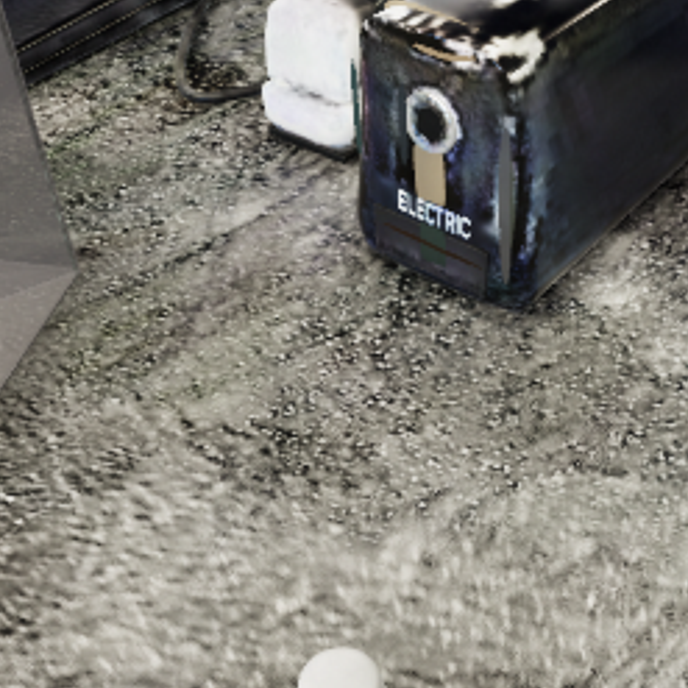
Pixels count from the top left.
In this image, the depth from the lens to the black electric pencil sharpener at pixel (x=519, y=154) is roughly 378 millimeters.
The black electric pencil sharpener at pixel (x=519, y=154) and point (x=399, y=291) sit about 83 millimeters from each other.
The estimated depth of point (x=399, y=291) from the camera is 438 millimeters.
